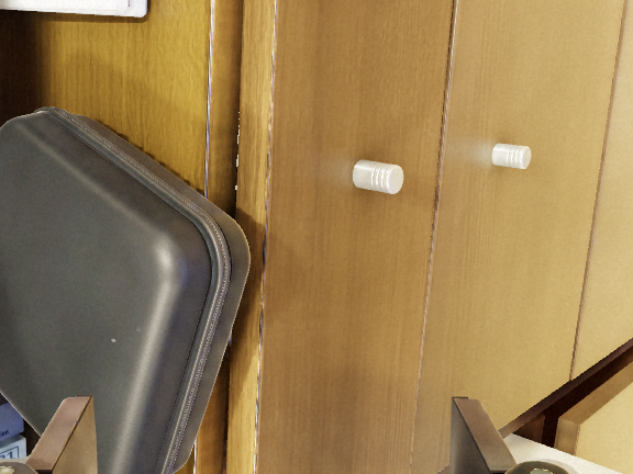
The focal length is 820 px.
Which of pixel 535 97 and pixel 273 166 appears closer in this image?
pixel 273 166

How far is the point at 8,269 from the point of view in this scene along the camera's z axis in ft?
0.992

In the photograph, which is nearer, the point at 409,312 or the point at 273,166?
the point at 273,166

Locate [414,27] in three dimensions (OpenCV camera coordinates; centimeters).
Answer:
(4.2, -8.9, 35.1)

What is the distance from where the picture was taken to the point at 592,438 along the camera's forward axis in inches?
25.18

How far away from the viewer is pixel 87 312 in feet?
0.901

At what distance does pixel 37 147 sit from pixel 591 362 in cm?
48.4

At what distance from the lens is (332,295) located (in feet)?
1.113

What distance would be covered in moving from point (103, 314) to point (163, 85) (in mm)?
90

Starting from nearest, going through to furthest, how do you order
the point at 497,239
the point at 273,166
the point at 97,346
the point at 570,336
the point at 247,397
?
the point at 97,346 → the point at 273,166 → the point at 247,397 → the point at 497,239 → the point at 570,336

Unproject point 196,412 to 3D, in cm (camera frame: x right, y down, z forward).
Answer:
(-4.4, 6.4, 29.5)

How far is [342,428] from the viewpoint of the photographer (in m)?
0.364

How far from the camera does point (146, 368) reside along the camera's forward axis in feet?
0.867

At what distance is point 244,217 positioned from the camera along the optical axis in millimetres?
304

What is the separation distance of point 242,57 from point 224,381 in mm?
128

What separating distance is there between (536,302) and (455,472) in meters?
0.354

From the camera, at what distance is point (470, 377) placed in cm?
46.2
